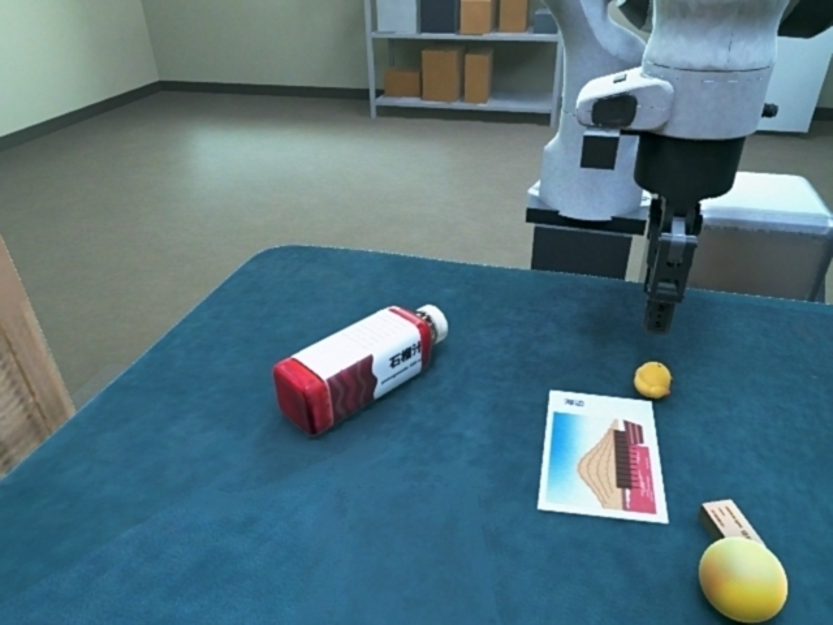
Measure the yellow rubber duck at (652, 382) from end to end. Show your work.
Physical size: about 3.3 cm
Endpoints: (650, 396), (655, 362)
Size in the image = sqrt((655 - 650)^2 + (396 - 362)^2) = 34 px
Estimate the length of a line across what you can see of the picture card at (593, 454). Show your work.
Physical size: about 9.4 cm
Endpoints: (544, 449), (659, 462)
Size in the image = sqrt((659 - 544)^2 + (462 - 449)^2) = 116 px
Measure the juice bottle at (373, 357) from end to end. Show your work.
Physical size: about 17.3 cm
Endpoints: (279, 408), (434, 324)
Size in the image = sqrt((434 - 279)^2 + (408 - 324)^2) = 176 px
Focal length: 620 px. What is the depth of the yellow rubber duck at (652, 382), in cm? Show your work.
Depth = focal length * physical size / size in the image = 620 * 3.3 / 34 = 60.2 cm
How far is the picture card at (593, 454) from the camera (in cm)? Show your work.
Depth = focal length * physical size / size in the image = 620 * 9.4 / 116 = 50.2 cm
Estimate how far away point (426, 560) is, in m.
0.439
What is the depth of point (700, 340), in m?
0.659
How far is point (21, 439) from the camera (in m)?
0.596
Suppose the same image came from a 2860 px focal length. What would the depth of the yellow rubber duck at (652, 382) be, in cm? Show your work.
Depth = focal length * physical size / size in the image = 2860 * 3.3 / 34 = 277.6 cm
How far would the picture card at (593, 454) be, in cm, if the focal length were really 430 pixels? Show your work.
Depth = focal length * physical size / size in the image = 430 * 9.4 / 116 = 34.8 cm
